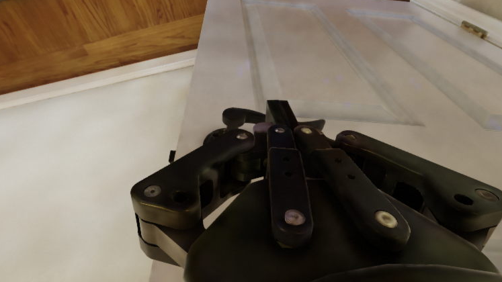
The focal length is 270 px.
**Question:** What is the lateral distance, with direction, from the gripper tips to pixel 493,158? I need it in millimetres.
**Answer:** Estimate: 321 mm to the right.

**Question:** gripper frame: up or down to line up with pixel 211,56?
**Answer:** It's down.

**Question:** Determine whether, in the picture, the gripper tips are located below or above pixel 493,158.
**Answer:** The gripper tips appear above pixel 493,158 in the picture.

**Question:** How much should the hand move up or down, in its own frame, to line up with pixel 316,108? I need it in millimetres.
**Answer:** The gripper should go 98 mm down.

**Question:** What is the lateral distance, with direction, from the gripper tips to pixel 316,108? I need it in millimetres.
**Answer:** Estimate: 107 mm to the right.

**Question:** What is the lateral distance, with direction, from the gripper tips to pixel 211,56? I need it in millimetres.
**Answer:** Estimate: 63 mm to the left.

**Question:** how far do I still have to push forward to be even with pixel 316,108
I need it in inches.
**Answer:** 8.8 in along the approach axis.

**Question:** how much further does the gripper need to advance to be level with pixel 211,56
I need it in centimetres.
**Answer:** 35.7 cm from the fingertips.

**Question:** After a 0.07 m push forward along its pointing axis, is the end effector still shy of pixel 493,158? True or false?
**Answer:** true

